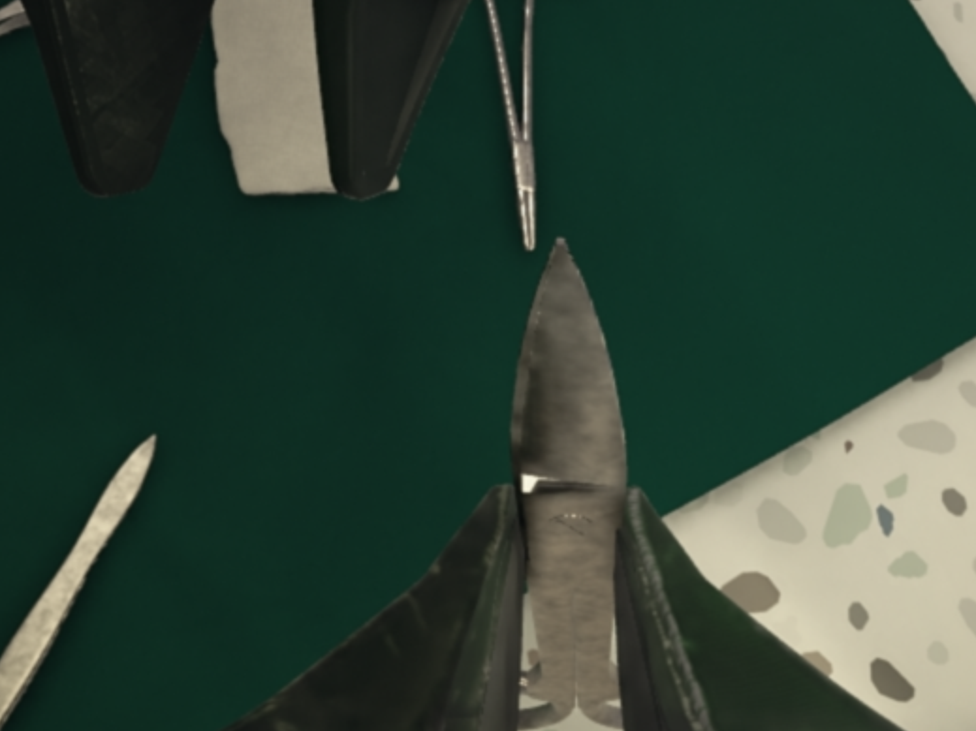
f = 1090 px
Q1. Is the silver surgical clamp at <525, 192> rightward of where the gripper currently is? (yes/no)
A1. No

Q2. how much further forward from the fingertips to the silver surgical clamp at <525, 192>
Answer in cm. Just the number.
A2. 21.0

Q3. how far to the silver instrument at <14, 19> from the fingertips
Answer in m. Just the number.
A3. 0.295

